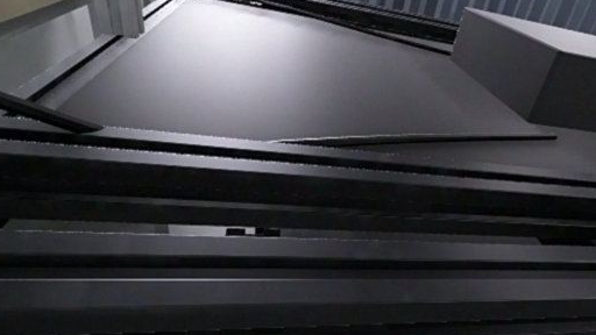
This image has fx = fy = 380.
> How far is pixel (480, 119) from where the picture was taken, in m? Tell me briefly.
About 0.339 meters.
> How far is pixel (475, 42) from where the picture was taken, in m? Tell me briefly.
About 0.470 meters.
> How far is pixel (321, 172) from where the picture was taken, in m? Tell me briefly.
About 0.174 meters.
